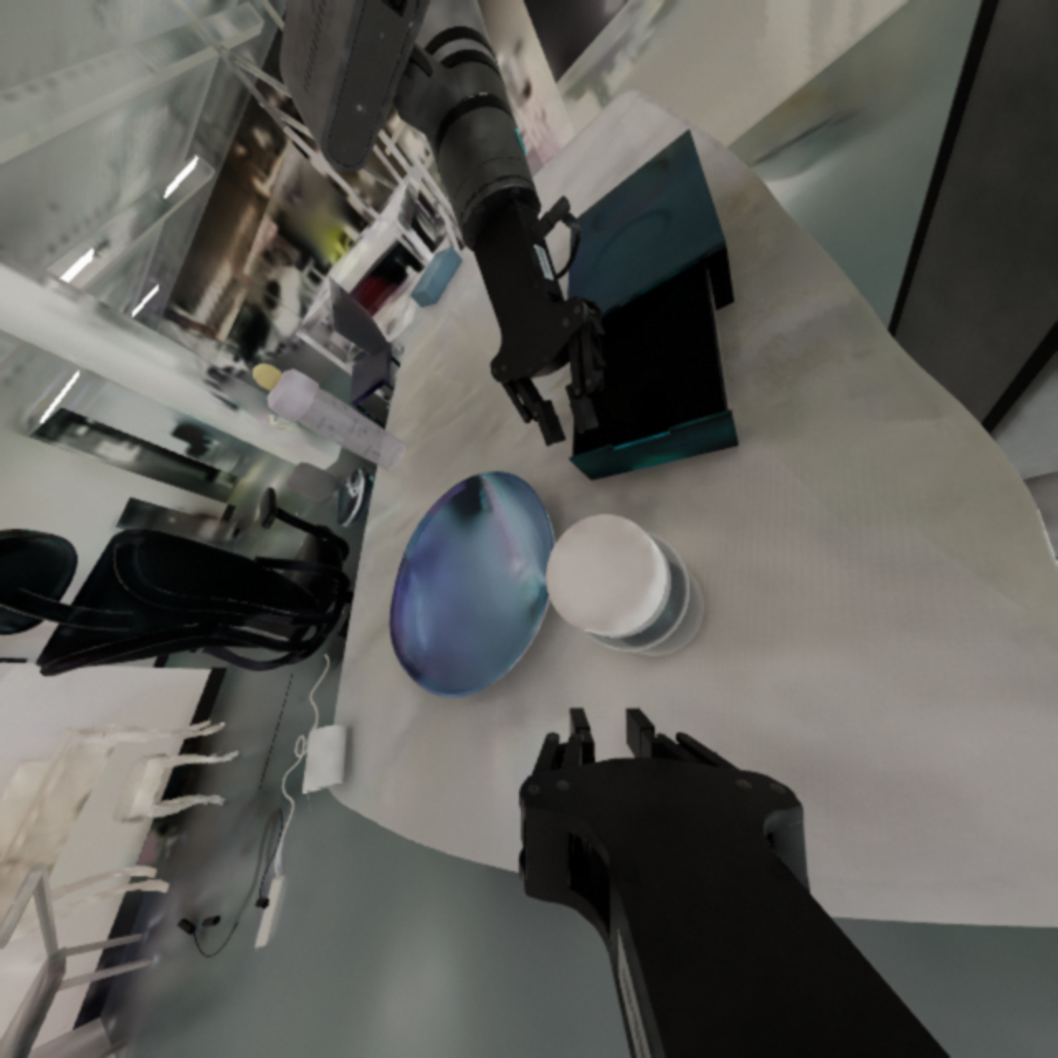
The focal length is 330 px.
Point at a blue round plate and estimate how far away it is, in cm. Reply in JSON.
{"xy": [463, 620], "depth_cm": 37.0}
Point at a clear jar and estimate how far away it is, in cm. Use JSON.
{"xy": [680, 614], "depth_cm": 19.0}
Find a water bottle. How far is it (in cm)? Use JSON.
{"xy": [374, 437], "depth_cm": 58.0}
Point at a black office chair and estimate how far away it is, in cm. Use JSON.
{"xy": [210, 599], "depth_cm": 107.2}
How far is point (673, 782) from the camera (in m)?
0.109
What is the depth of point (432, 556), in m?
0.447
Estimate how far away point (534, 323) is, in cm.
22.0
